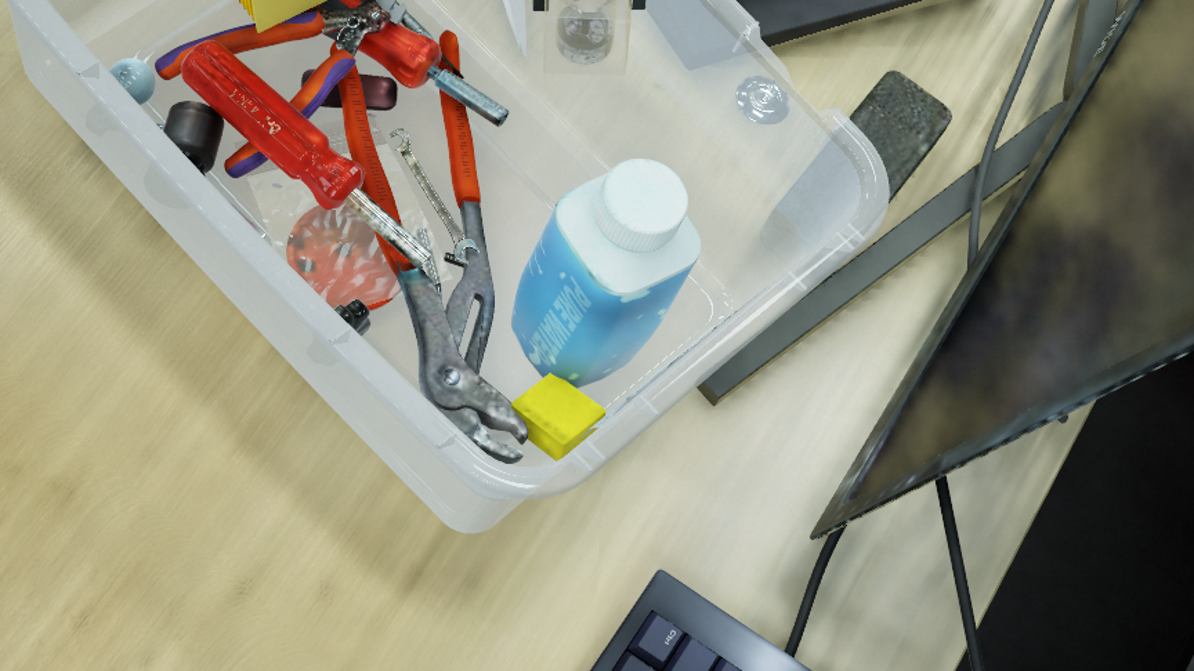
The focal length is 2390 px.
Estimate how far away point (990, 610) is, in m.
2.06
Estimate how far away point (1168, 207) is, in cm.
101.4
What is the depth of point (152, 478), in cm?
111.9
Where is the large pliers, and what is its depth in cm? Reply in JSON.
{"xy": [481, 403], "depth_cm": 115.9}
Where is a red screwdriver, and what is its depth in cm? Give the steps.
Position in the image: (295, 142)
Opposite edges: (191, 51), (426, 263)
Size in the image = √((426 - 191)² + (263 - 51)²) = 316 px
Actual size ≈ 15.6 cm
Depth = focal length · actual size / size in the image = 2390 · 15.6 / 316 = 118.0 cm
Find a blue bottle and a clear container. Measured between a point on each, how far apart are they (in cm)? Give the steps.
Blue bottle: at (603, 322), depth ≈ 111.8 cm
Clear container: at (585, 50), depth ≈ 110.9 cm
Difference across the image ≈ 12.7 cm
Depth difference = 111.8 - 110.9 = 0.9 cm
Straight-line distance = √(difference across the image² + depth difference²) = √(12.7² + 0.9²) = 12.7 cm
